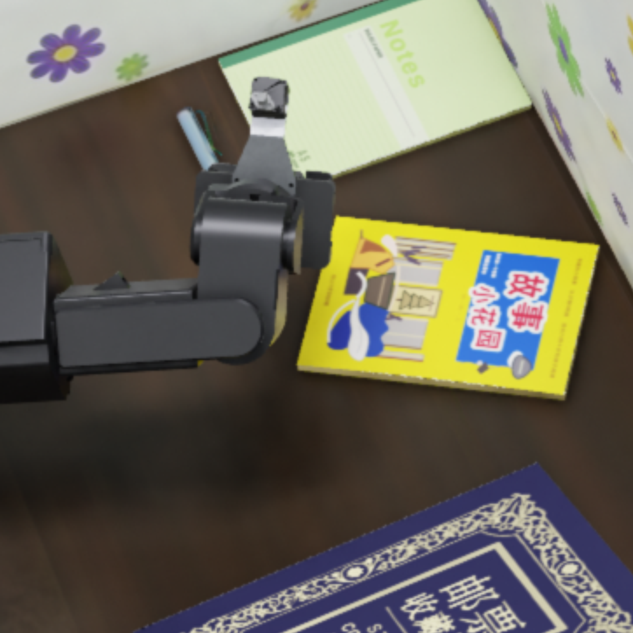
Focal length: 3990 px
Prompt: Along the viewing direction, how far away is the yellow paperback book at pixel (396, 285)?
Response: It's roughly 10.0 ft from the lens.

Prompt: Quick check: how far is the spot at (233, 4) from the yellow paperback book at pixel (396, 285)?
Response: Estimated: 1.0 ft.

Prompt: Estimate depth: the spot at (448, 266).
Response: Around 10.0 ft.

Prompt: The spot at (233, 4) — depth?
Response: About 10.5 ft from the camera.

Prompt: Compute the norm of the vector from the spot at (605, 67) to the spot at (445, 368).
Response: About 1.0 ft, straight-line.

